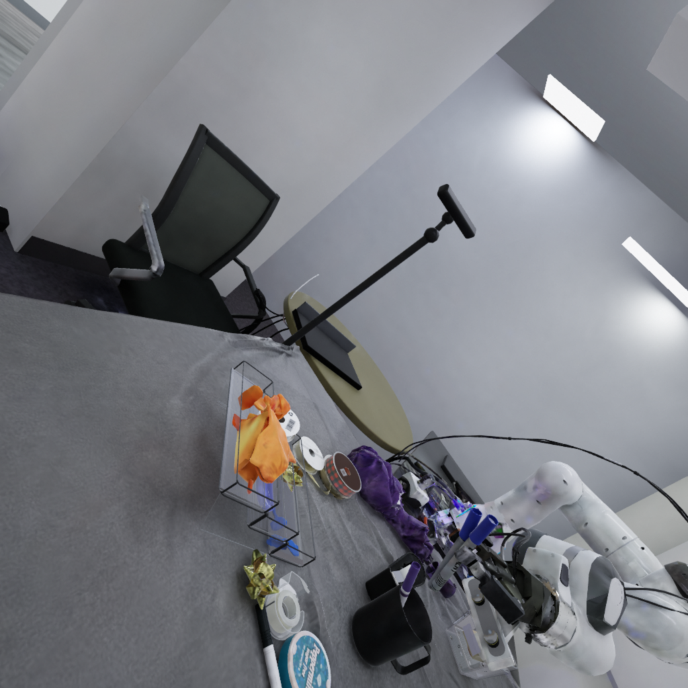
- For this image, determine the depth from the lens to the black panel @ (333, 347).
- ~1.563 m.
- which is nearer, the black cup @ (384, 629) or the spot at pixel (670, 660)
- The black cup @ (384, 629).
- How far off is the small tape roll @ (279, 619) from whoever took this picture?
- ~0.462 m.
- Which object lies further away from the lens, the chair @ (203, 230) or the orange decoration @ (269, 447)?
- The chair.
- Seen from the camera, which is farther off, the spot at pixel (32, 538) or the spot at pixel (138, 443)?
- The spot at pixel (138, 443).
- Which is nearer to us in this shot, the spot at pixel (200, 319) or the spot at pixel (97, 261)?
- The spot at pixel (200, 319).
